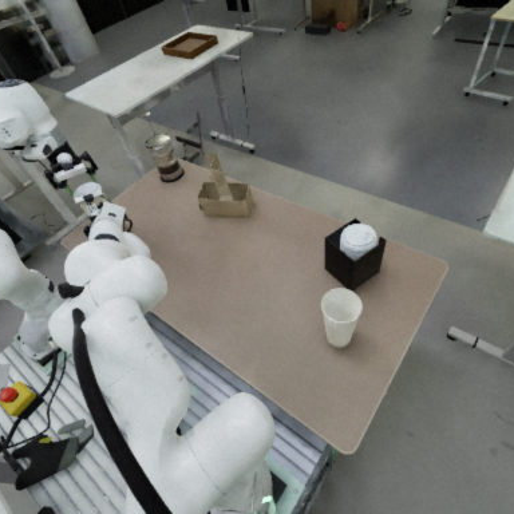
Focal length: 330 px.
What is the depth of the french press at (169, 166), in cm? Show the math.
Actual size ≈ 14.2 cm
Edges: (162, 150), (175, 181)
Size in the image = sqrt((175 - 162)^2 + (181 - 150)^2) = 34 px
Depth = focal length * actual size / size in the image = 330 * 14.2 / 34 = 137.8 cm
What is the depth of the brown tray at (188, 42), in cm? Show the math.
Actual size ≈ 31.5 cm
Edges: (170, 56), (209, 34)
Size in the image = sqrt((209 - 170)^2 + (56 - 34)^2) = 45 px
Depth = focal length * actual size / size in the image = 330 * 31.5 / 45 = 231.0 cm
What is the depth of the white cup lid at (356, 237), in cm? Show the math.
Actual size ≈ 8.9 cm
Edges: (341, 237), (377, 237)
Size in the image = 377 - 341 = 36 px
Depth = focal length * actual size / size in the image = 330 * 8.9 / 36 = 81.6 cm
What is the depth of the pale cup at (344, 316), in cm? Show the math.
Actual size ≈ 9.1 cm
Edges: (324, 320), (361, 313)
Size in the image = sqrt((361 - 324)^2 + (320 - 313)^2) = 38 px
Depth = focal length * actual size / size in the image = 330 * 9.1 / 38 = 79.0 cm
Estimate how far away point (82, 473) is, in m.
0.89
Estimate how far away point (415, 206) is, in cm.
231.6
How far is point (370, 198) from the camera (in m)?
2.43
